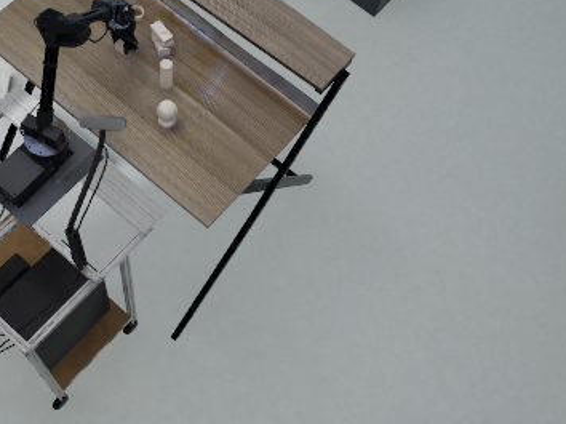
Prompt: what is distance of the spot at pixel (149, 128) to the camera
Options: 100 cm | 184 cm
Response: 184 cm

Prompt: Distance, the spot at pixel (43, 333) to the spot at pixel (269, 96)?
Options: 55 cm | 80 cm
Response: 80 cm

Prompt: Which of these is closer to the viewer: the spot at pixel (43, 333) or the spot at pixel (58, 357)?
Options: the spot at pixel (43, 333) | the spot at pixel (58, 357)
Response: the spot at pixel (43, 333)

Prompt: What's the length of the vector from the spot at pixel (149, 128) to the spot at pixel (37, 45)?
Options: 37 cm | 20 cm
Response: 37 cm

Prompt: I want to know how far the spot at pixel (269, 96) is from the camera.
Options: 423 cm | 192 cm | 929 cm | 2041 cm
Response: 192 cm

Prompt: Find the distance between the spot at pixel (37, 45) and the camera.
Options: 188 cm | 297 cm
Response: 188 cm

